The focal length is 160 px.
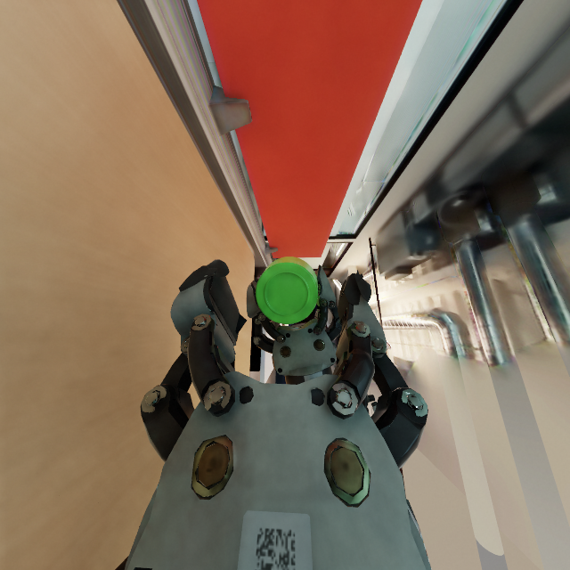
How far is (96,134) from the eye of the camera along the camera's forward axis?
169mm

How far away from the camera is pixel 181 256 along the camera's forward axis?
11.68 inches

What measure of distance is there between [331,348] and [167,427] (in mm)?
158

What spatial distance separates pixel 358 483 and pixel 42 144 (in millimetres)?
286

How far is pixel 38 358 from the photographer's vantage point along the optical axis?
129 millimetres

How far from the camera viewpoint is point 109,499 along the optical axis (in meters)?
0.178

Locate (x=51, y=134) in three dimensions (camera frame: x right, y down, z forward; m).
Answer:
(-0.194, -0.126, 0.137)

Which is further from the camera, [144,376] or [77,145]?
[144,376]

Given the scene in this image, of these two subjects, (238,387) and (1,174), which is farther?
(1,174)

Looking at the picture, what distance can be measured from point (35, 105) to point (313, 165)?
1.483 feet

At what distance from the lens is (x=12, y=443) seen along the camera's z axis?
0.116 m

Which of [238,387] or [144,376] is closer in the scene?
[238,387]

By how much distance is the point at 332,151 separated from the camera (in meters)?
0.408

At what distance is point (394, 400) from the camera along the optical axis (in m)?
0.066

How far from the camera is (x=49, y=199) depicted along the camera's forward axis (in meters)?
0.136

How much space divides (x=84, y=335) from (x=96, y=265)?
0.068 meters

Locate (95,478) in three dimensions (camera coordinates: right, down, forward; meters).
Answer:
(-0.190, 0.194, 0.165)
